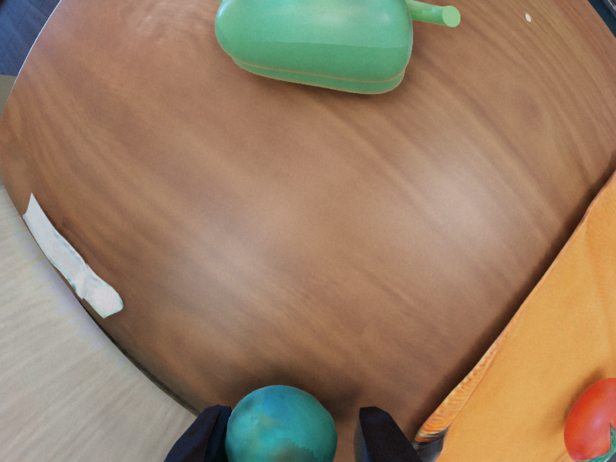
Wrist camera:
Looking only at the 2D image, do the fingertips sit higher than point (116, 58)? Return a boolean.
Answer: false
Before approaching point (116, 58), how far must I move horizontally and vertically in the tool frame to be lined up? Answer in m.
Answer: left by 0.085m and up by 0.168m
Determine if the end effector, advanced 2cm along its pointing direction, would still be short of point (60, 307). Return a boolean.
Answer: false
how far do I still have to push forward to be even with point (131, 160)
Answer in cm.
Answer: 0.9cm
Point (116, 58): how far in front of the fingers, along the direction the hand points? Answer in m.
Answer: 0.006m
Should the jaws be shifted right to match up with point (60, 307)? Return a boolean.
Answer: false
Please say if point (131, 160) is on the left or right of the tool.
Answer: left
